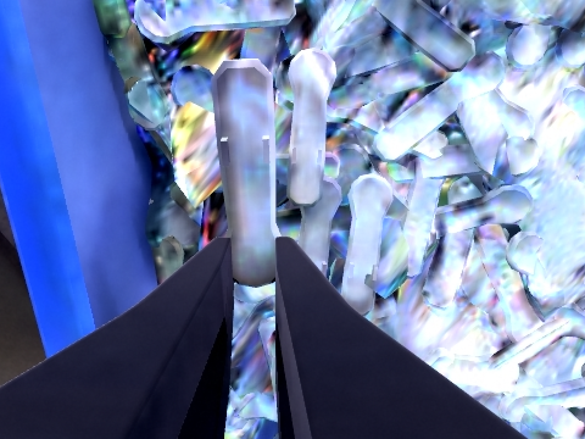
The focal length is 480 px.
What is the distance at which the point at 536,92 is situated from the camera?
0.135 metres

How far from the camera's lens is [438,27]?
0.123 metres

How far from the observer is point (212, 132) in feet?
0.405

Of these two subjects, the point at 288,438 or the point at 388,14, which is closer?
the point at 288,438

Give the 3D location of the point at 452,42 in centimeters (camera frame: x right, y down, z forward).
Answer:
(4.1, -4.5, 12.4)

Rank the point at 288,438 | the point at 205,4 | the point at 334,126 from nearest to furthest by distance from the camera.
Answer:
the point at 288,438 → the point at 205,4 → the point at 334,126

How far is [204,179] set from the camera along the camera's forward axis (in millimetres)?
120

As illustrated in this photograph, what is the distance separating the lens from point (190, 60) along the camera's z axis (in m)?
0.124

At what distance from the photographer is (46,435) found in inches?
1.19

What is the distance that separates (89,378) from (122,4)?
103mm

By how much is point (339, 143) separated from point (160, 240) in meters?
0.059

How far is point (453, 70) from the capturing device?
0.416ft

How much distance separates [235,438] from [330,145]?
0.325 feet

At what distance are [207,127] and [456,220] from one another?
0.247ft

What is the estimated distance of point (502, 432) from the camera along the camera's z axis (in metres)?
0.032

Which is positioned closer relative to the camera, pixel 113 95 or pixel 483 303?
pixel 113 95

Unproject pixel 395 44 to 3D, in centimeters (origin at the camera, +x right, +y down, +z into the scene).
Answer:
(2.8, -4.7, 12.9)
